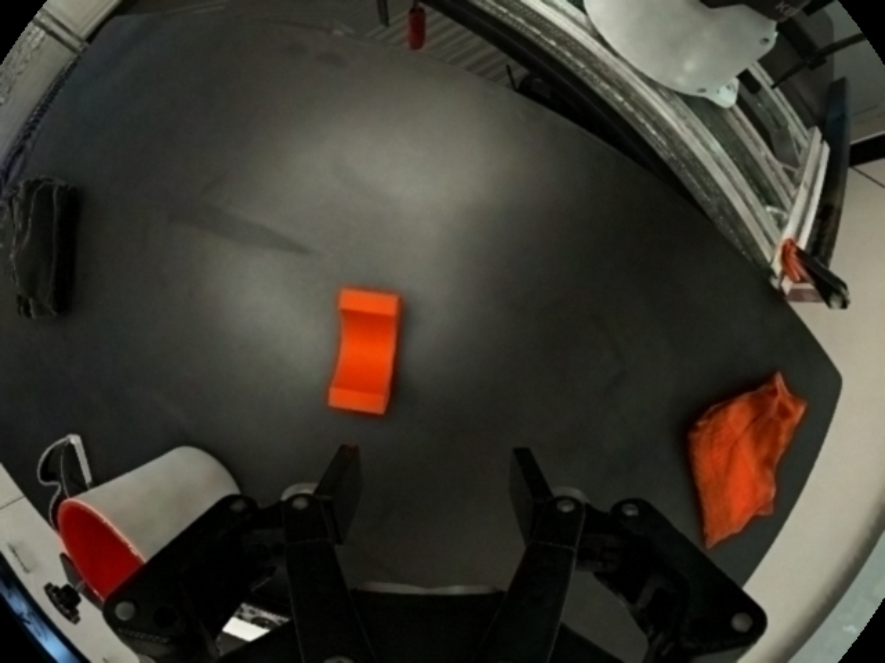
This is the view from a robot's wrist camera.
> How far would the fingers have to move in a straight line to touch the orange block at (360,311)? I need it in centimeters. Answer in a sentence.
Distance from the claw tips to the orange block at (360,311) is estimated at 8.1 cm.
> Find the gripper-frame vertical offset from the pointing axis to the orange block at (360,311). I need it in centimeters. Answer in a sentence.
The up/down move of the end effector in its own frame that lines it up with the orange block at (360,311) is 5.7 cm up.
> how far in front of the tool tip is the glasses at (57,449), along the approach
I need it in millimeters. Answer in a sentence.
In the gripper's forward direction, the gap from the tips to the glasses at (57,449) measures 33 mm.
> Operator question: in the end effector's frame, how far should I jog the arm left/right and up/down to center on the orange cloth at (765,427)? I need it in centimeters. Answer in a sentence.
The sideways and vertical offset from the gripper's axis to the orange cloth at (765,427) is 28.5 cm right and 4.2 cm down.
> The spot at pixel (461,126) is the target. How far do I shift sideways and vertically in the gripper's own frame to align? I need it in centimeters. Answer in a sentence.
The sideways and vertical offset from the gripper's axis to the spot at pixel (461,126) is 1.5 cm right and 16.9 cm up.
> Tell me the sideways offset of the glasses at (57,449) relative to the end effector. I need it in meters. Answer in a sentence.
To line the gripper up with the glasses at (57,449), it needs to move 0.368 m left.
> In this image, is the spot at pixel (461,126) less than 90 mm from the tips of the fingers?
No.
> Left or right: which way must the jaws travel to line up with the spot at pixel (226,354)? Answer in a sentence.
Compared with the jaws, the spot at pixel (226,354) is off to the left.
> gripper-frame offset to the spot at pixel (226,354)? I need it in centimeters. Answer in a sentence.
Measured from the fingertips in the gripper's own frame, the spot at pixel (226,354) lies 13.5 cm left, 2.8 cm up and 6.6 cm forward.
